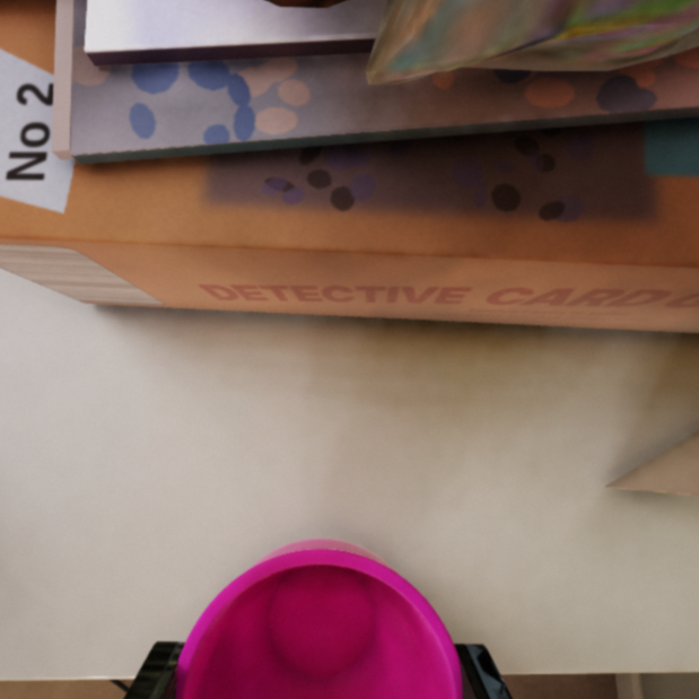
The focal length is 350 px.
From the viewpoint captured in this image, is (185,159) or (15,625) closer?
(185,159)

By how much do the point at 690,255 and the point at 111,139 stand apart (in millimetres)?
121

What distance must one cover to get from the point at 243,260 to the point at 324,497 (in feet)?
0.265

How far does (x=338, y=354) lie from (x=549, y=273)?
0.067 m

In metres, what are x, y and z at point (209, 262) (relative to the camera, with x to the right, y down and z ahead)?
(-0.033, -0.020, 0.082)

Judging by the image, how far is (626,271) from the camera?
80 millimetres

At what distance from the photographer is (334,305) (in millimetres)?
112

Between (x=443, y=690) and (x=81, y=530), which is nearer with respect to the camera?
(x=443, y=690)

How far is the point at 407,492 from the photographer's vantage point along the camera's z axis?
0.117 metres

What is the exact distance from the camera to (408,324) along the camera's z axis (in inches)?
5.00

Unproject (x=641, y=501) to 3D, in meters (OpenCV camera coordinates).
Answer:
(0.097, 0.051, 0.120)

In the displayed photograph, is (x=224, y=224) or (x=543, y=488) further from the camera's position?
(x=543, y=488)

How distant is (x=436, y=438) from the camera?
121 mm

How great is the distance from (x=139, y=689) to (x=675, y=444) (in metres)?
0.163

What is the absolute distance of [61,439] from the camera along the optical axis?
115 millimetres

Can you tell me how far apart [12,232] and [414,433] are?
0.119 metres

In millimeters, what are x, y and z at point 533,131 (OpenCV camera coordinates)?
(39, -46, 80)

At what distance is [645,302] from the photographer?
0.323 feet

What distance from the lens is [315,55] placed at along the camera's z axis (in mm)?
77

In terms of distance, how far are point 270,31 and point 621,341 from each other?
139mm

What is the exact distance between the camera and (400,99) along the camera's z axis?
75 mm
